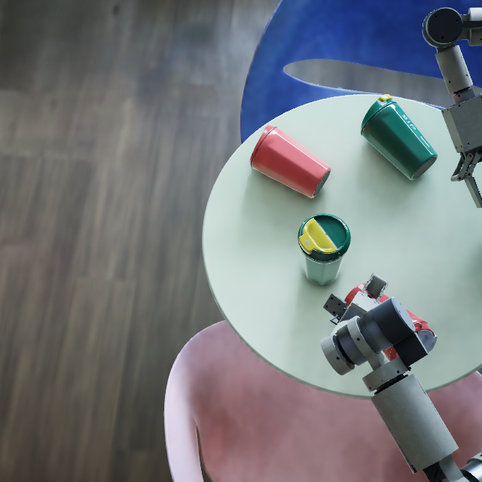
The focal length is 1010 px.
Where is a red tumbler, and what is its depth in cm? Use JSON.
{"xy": [297, 160], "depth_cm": 179.5}
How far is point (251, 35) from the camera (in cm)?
283.8
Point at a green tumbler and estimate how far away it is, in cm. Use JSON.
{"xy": [394, 138], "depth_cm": 180.8}
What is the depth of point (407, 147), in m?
1.801
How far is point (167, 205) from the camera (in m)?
2.618
